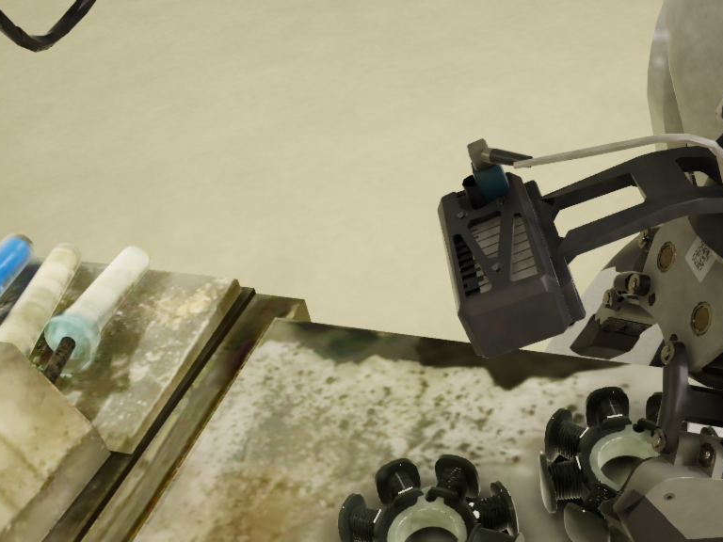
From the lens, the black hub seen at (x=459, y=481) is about 39.4 centimetres away.
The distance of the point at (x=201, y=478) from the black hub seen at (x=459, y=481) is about 14.8 centimetres.
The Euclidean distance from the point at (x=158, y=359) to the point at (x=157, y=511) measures 11.0 centimetres.
